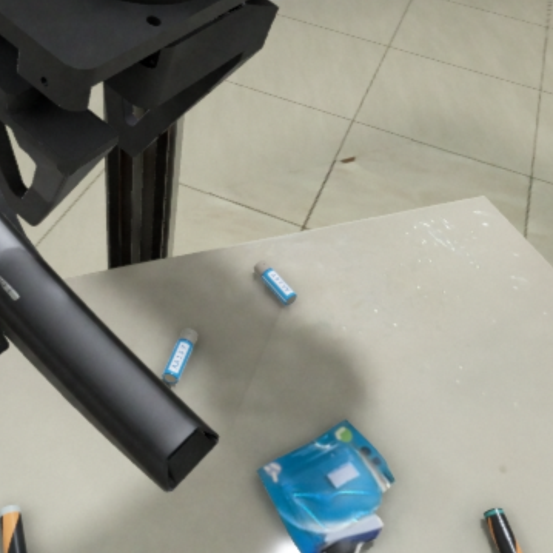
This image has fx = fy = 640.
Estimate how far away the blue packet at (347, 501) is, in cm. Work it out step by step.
Actual size ≈ 8.6 cm
Endpoints: (289, 534), (392, 476)
Size in pixels = √((392 − 289)² + (534 − 476)²) = 118 px
Distance from the camera = focal length × actual size / size in pixels = 640 × 8.6 / 118 = 46.6 cm
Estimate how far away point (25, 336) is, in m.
0.28
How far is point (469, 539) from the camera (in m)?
0.45
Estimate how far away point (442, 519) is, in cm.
46.0
